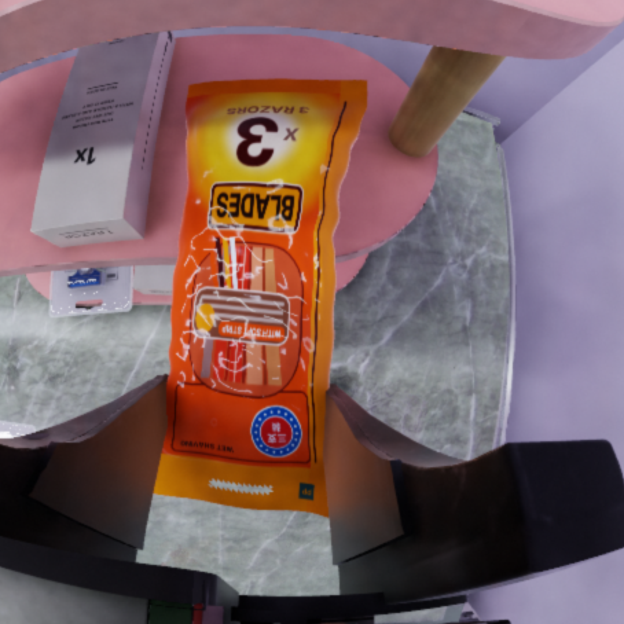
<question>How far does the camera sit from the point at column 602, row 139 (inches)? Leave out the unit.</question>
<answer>12.8</answer>
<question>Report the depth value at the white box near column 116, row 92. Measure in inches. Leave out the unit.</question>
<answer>6.8</answer>
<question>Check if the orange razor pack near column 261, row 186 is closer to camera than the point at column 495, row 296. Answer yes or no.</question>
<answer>yes</answer>
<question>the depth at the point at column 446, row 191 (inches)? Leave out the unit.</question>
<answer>17.3</answer>
